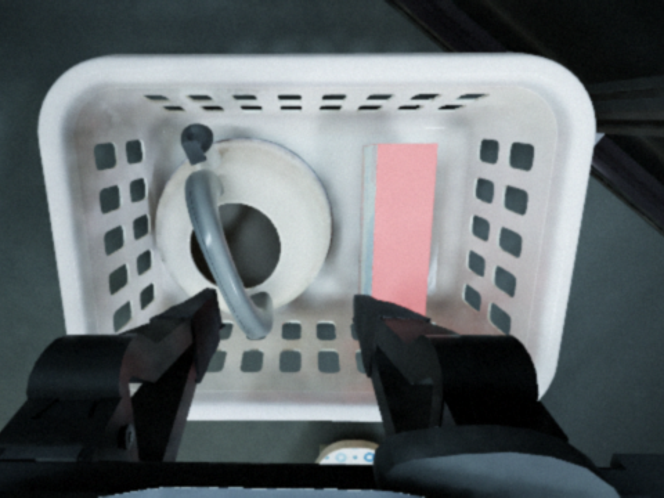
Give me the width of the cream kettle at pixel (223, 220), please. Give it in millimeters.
114 millimeters.
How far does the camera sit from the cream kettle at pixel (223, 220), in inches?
13.7 inches.
